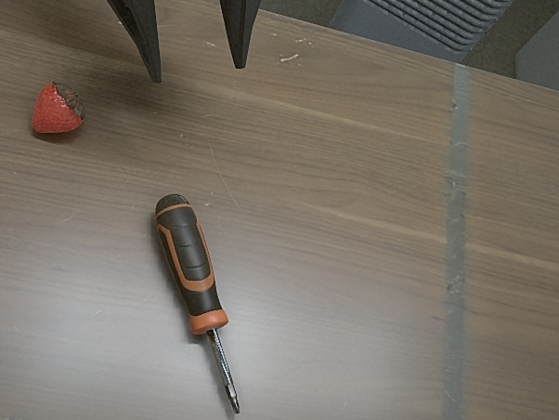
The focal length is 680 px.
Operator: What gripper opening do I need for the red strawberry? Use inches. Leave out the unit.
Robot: 1.6
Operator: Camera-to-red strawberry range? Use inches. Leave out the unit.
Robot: 23.0
